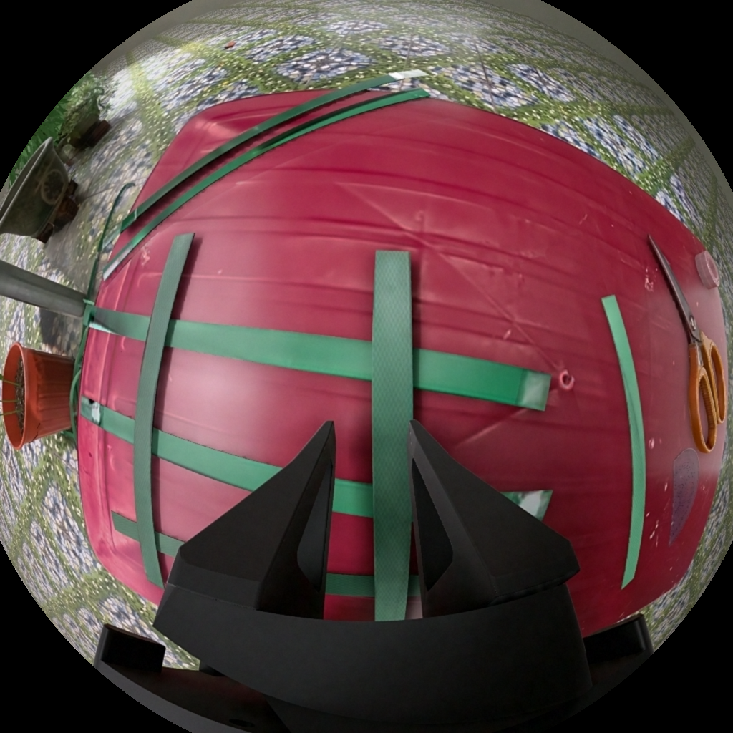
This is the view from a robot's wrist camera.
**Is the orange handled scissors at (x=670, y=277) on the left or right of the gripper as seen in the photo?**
Right

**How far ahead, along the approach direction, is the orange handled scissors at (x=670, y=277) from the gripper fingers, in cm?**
6 cm

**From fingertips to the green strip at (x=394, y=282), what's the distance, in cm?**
6 cm

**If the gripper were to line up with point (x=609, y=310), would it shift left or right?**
Right

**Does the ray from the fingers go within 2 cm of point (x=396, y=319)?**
Nope

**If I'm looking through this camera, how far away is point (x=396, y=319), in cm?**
12 cm

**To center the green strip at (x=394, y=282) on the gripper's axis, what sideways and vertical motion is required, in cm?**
1 cm to the right / 5 cm up

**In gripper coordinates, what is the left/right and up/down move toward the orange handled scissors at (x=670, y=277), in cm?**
25 cm to the right / 8 cm up

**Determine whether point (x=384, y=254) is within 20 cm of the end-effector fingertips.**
Yep

